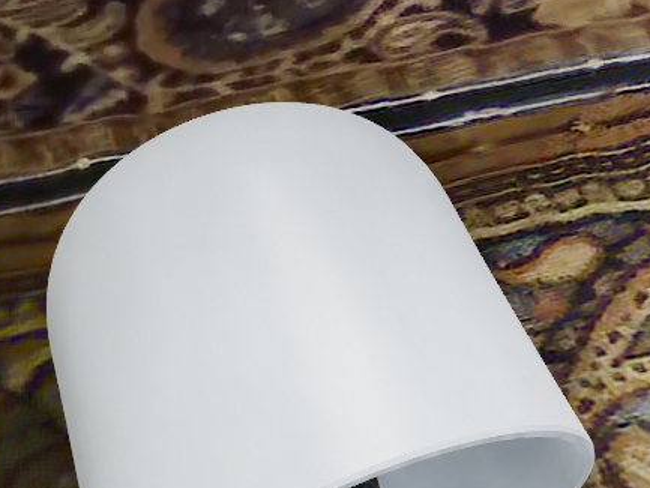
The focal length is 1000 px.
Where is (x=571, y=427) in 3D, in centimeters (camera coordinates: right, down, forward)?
(3.2, 2.4, 12.9)

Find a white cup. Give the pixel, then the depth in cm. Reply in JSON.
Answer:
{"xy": [234, 262], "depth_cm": 13.0}

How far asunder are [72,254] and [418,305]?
2.01 inches

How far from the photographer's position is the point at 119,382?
132 millimetres

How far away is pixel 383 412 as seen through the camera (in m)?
0.117

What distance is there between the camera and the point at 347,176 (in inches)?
5.52

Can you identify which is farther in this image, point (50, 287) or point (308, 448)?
point (50, 287)

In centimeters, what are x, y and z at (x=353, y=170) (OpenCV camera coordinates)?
(0.4, -1.0, 14.1)

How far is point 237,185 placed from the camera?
137mm

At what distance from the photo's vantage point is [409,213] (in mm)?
141

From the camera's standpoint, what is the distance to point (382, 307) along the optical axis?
12.6 centimetres

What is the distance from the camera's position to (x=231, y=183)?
13.7 cm

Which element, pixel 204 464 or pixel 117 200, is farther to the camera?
pixel 117 200

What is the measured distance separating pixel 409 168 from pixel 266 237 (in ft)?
0.096

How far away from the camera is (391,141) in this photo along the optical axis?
153 mm

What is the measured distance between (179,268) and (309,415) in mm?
28
